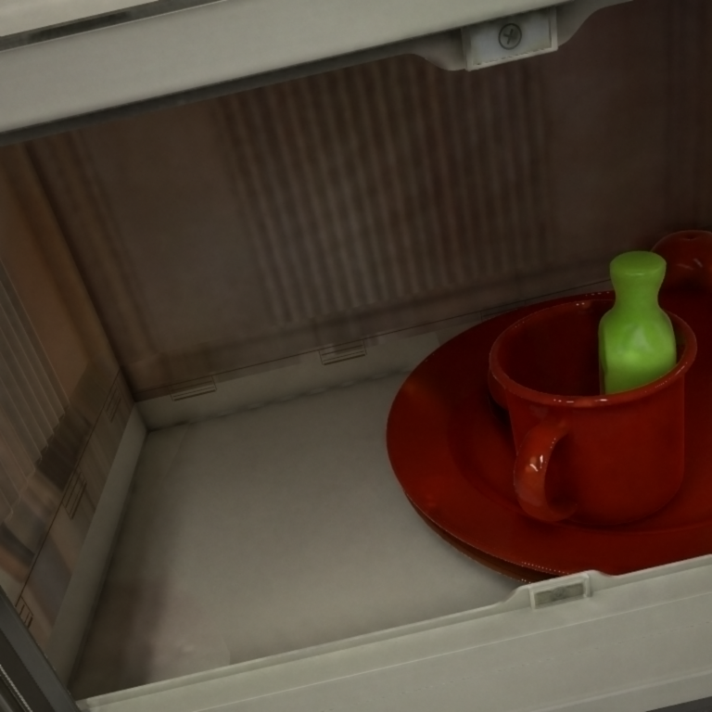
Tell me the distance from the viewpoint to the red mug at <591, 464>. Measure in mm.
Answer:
303mm.
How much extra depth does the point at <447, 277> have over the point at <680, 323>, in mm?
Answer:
186mm.
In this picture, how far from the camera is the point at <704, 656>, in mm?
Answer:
264mm.
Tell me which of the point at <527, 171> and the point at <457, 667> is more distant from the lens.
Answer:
The point at <527, 171>.
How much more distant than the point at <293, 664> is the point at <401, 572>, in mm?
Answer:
86mm.
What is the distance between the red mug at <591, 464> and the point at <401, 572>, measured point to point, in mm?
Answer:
109mm.
